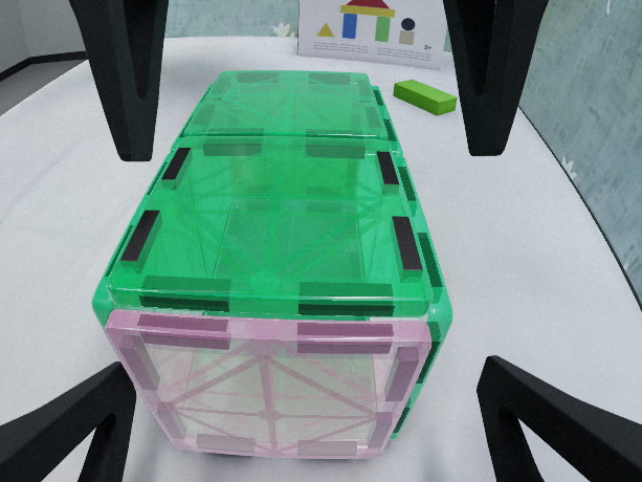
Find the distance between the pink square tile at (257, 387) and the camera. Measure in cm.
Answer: 9.8
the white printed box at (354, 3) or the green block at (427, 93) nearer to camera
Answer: green block
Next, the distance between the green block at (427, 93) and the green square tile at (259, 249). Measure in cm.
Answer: 33.8
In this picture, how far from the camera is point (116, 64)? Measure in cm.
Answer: 7.4
